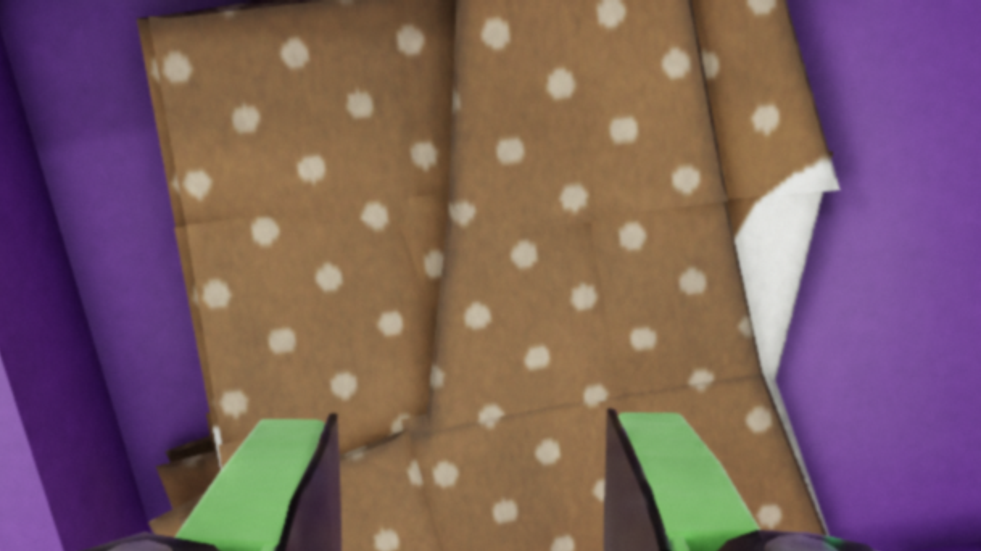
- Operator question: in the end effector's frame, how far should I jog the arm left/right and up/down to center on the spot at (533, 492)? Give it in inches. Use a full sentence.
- The sideways and vertical offset from the gripper's axis to the spot at (533, 492) is 0.9 in to the right and 3.3 in down.
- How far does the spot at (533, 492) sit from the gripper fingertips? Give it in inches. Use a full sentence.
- The spot at (533, 492) lies roughly 10.4 in from the fingertips.
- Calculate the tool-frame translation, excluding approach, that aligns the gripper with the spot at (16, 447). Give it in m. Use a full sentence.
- The in-plane displacement from the gripper axis to the spot at (16, 447) amounts to 0.141 m to the left and 0.057 m down.
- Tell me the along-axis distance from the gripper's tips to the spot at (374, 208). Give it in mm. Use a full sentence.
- Ignoring sideways offset, the spot at (374, 208) is ahead of the fingertips along the gripper's pointing direction by 241 mm.
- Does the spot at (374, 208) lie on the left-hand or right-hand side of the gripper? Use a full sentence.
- Relative to my fingers, the spot at (374, 208) is on my left.
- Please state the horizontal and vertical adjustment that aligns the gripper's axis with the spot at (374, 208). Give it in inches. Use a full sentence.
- The alignment correction needed for the spot at (374, 208) in the gripper's frame is 1.2 in to the left and 0.6 in up.
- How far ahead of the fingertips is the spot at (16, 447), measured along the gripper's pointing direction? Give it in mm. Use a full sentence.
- The approach depth from the fingertips to the spot at (16, 447) is about 218 mm.
